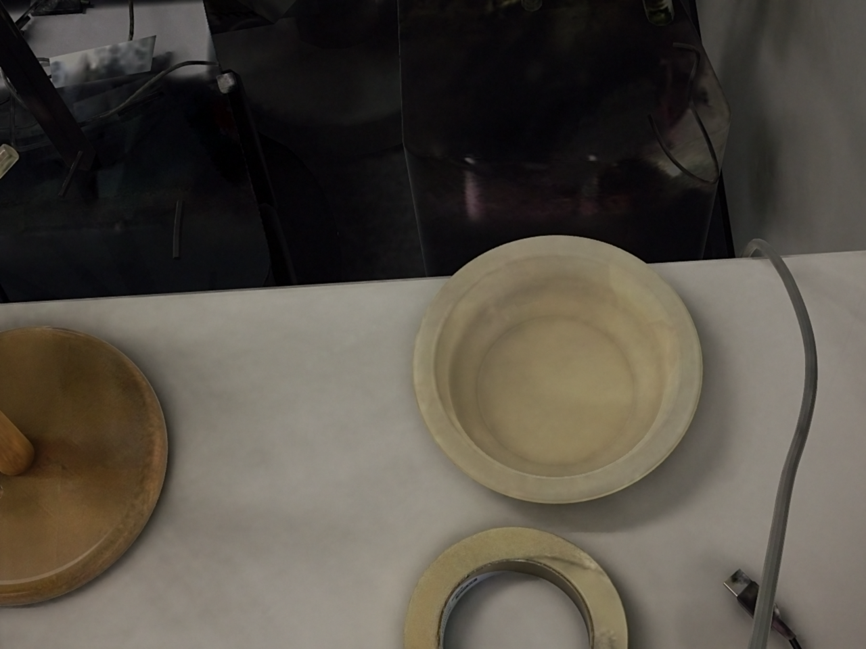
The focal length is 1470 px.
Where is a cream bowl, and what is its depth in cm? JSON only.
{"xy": [534, 397], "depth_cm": 83.8}
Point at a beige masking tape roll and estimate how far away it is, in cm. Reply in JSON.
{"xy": [425, 623], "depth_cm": 76.5}
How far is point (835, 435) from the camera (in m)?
0.817
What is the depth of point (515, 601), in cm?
79.1
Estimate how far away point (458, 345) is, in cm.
84.1
